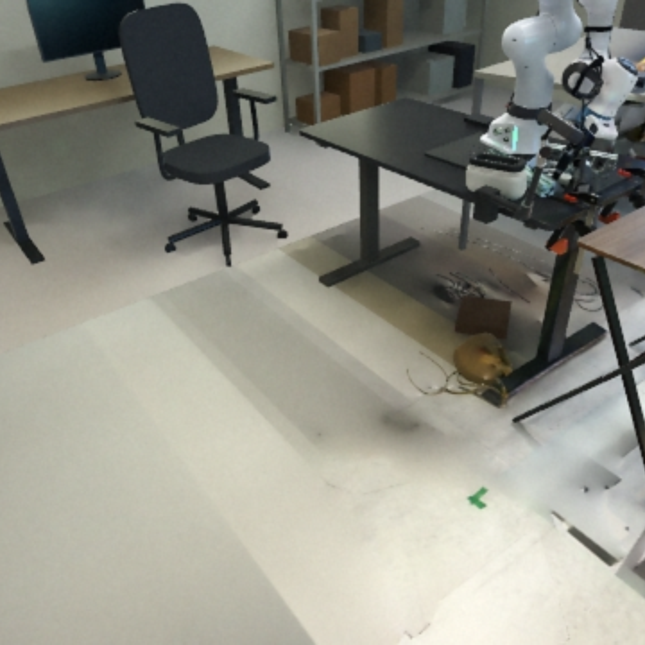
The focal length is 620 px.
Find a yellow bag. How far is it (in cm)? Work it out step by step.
Location: (484, 355)
Edges: (453, 359), (511, 372)
Size in the image = √((511 - 453)² + (372 - 359)²) = 59 px
Real size ≈ 21.0 cm
Depth = focal length × real size / size in the image = 620 × 21.0 / 59 = 220.7 cm
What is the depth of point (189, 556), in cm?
174.7
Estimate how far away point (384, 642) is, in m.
1.515
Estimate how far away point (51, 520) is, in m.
1.879
